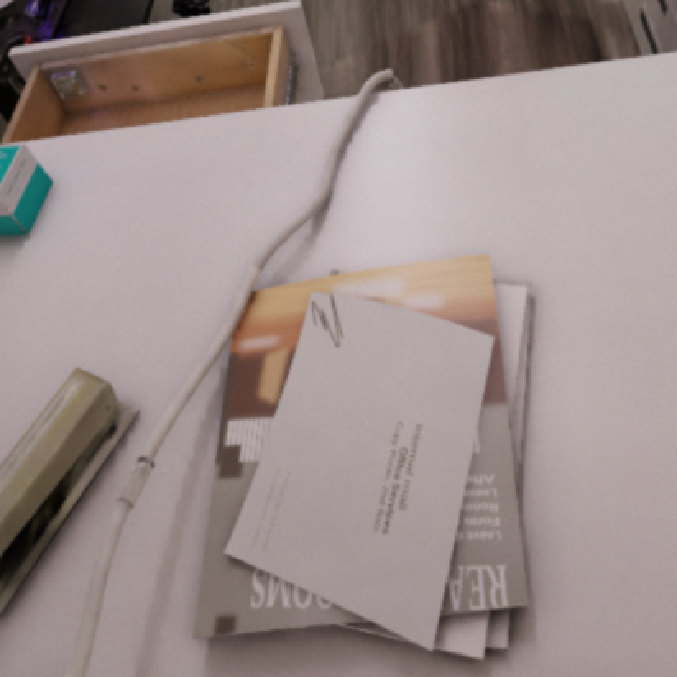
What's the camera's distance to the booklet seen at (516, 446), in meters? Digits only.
0.483
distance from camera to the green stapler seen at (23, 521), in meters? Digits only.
0.490
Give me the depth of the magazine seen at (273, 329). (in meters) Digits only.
0.557
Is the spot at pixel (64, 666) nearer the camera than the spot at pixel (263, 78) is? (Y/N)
Y
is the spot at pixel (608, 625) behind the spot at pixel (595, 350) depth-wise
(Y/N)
N
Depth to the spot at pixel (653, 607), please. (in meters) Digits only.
0.427
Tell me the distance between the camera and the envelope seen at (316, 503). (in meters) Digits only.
0.468
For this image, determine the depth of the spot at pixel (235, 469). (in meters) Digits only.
0.496
